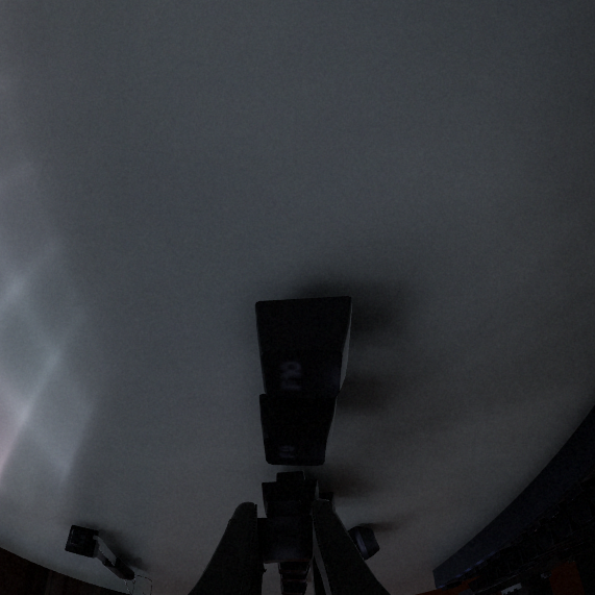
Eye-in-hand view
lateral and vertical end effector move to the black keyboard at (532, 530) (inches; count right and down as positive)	(5.0, 2.7)
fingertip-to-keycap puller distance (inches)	7.4
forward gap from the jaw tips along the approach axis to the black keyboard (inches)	0.7
